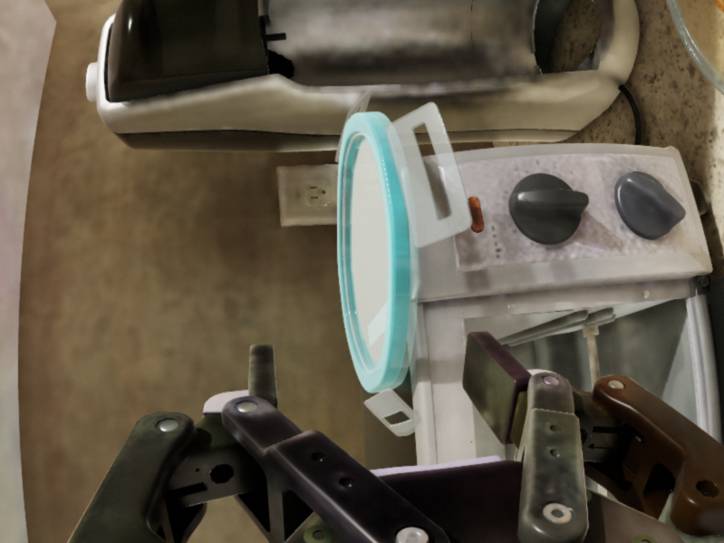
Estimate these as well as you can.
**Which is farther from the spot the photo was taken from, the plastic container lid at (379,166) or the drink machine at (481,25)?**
the drink machine

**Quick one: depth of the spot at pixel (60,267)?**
50.8 cm

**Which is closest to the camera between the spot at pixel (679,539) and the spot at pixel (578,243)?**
the spot at pixel (679,539)

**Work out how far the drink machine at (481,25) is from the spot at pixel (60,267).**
50.8 cm

